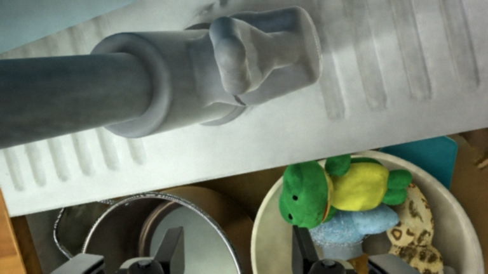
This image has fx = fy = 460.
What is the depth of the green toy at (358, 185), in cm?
24.7
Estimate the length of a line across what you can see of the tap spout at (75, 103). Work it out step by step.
True size ≈ 2.2 cm
Opposite edges: (73, 55), (77, 131)
Size in the image = √((77 - 73)² + (131 - 55)²) = 76 px
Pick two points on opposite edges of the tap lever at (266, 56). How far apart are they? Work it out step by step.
True size ≈ 3.1 cm
Opposite edges: (260, 12), (273, 99)
Size in the image = √((273 - 260)² + (99 - 12)²) = 88 px
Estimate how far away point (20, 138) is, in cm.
10.7
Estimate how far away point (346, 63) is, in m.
0.202
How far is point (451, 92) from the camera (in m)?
0.189
